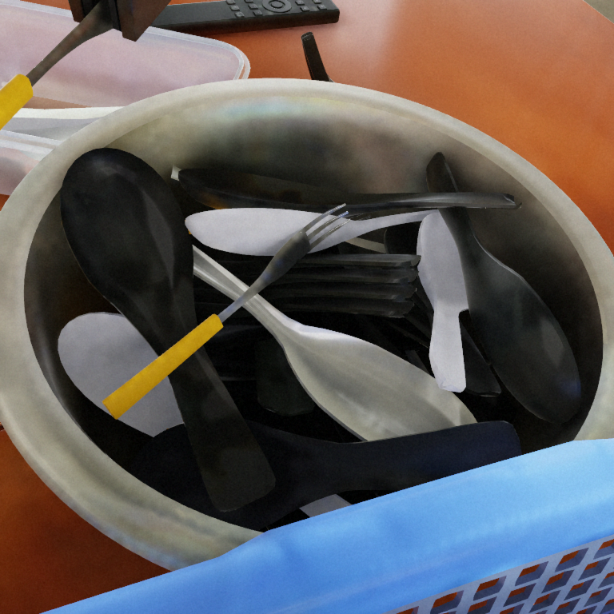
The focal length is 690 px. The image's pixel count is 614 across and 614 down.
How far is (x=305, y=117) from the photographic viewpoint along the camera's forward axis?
364 millimetres

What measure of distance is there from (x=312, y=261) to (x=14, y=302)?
116 mm

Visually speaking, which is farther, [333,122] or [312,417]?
[333,122]

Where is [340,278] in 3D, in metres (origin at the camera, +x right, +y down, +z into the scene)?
(0.014, -0.012, 0.279)

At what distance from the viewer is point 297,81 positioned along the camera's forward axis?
363 mm

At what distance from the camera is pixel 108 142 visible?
0.314 metres

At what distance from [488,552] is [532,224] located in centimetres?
19.1

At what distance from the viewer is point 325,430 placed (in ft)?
0.978

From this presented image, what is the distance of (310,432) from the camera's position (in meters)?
0.298

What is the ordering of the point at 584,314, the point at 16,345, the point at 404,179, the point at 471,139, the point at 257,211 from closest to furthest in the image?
the point at 16,345, the point at 257,211, the point at 584,314, the point at 471,139, the point at 404,179

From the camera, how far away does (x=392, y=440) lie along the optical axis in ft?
0.807

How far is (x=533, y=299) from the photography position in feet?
0.894

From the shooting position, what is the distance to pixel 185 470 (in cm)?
29.2

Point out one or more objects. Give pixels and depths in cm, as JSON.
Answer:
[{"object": "yellow handled fork", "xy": [85, 31], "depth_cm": 19.0}, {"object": "white spoon", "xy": [220, 230], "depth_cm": 27.6}, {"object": "black spoon", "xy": [109, 218], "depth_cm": 29.4}]

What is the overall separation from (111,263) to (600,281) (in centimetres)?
20.8

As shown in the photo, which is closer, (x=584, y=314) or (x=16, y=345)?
(x=16, y=345)

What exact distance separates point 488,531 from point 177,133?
9.56 inches

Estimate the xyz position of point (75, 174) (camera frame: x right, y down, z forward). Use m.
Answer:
(-0.097, -0.055, 0.288)
